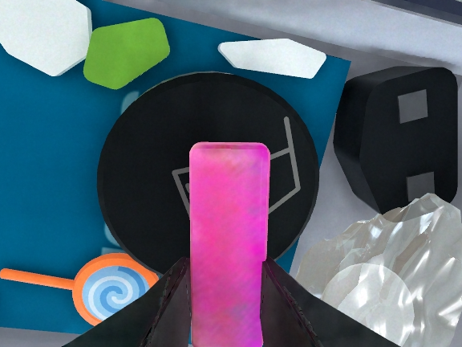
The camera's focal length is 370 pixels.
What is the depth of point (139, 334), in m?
0.06
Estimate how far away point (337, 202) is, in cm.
20.4
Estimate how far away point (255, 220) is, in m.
0.11
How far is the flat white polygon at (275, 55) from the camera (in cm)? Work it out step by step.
Actual span ≈ 4.5 cm
Edge pixels: (218, 47), (324, 62)
Span in pixels = √((324 - 218)² + (62 - 47)²) = 107 px
Distance from the camera = focal length · actual span / span in pixels = 370 · 4.5 / 107 = 15.6 cm
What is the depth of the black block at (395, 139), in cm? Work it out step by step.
Actual span ≈ 6.5 cm
Edge pixels: (395, 65), (395, 208)
Span in pixels = 208 - 65 = 143 px
Distance from the camera = focal length · actual span / span in pixels = 370 · 6.5 / 143 = 16.8 cm
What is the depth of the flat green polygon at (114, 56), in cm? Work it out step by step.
Actual span ≈ 3.3 cm
Edge pixels: (85, 62), (169, 46)
Span in pixels = √((169 - 85)² + (62 - 46)²) = 86 px
Distance from the camera = focal length · actual span / span in pixels = 370 · 3.3 / 86 = 14.2 cm
